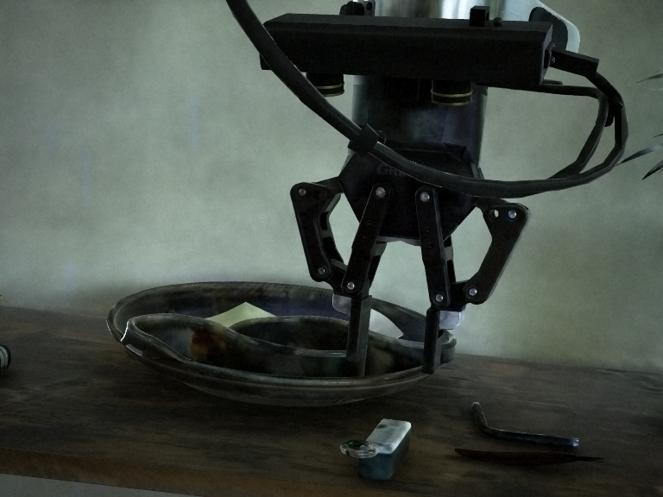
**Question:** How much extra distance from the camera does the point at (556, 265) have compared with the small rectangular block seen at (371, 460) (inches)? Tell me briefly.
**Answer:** The gap is 13.4 in.

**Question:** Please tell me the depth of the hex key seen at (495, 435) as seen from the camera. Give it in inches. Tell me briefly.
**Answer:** It's 21.1 in away.

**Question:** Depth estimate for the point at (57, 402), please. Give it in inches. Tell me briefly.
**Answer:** 21.0 in.

